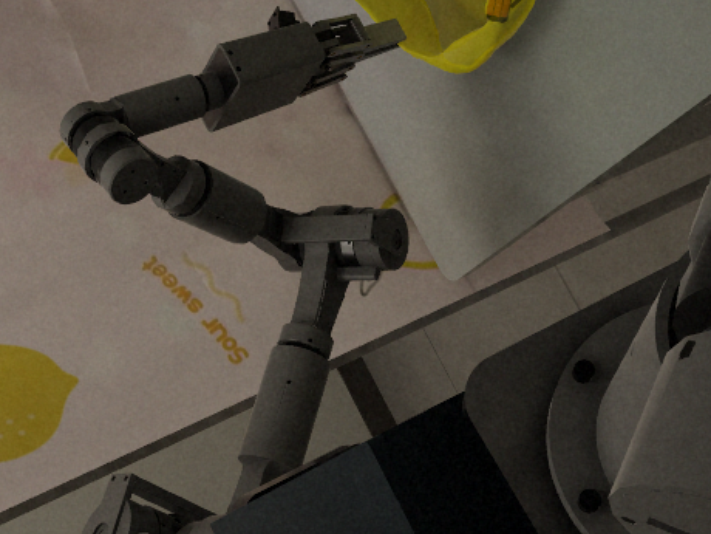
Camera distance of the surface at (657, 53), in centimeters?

Looks like 100.8 cm.

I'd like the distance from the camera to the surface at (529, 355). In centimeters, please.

Somewhere near 48.6 cm.

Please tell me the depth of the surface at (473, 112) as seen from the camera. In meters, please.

I'd estimate 1.244 m.

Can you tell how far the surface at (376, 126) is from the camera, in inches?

Maybe 55.5 in.

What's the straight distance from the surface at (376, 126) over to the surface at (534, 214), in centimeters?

27.3 cm or so.

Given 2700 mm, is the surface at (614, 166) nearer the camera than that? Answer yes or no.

Yes.

